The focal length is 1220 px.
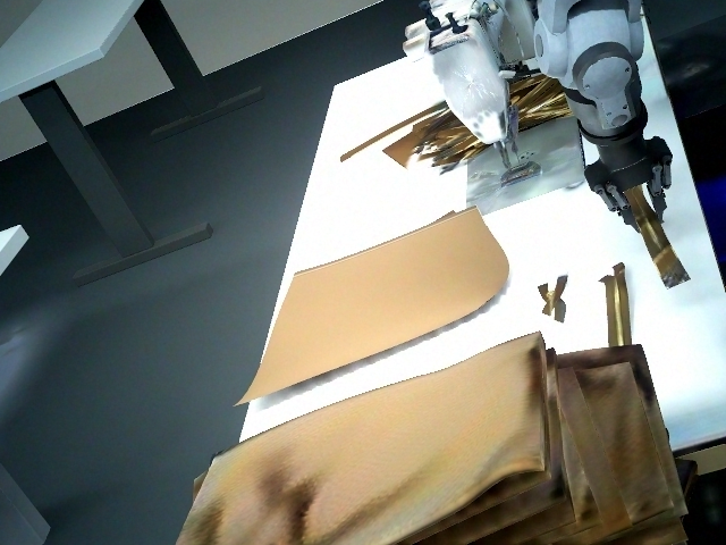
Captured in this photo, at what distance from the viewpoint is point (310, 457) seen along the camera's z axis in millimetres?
1077

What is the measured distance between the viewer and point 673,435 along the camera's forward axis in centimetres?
116.6

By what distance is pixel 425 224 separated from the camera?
1748 millimetres

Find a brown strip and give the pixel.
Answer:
[674, 269]

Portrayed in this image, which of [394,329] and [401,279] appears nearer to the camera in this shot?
[394,329]

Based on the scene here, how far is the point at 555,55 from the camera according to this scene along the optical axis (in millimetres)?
1150

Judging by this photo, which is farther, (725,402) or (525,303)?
(525,303)

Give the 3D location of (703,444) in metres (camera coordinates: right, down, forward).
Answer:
(0.317, 0.160, 1.138)

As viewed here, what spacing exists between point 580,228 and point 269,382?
1.433 ft

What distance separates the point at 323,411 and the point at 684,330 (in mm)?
408

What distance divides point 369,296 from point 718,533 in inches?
30.08

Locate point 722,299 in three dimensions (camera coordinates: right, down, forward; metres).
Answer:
(0.383, 0.028, 1.305)

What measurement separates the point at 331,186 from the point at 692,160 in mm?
813

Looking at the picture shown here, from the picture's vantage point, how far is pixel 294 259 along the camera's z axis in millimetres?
1843

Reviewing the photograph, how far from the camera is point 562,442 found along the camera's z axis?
3.200ft

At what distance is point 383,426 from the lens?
1074 mm

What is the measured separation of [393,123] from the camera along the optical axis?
2.113 meters

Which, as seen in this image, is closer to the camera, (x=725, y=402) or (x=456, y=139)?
(x=725, y=402)

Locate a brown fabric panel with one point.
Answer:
[465, 266]
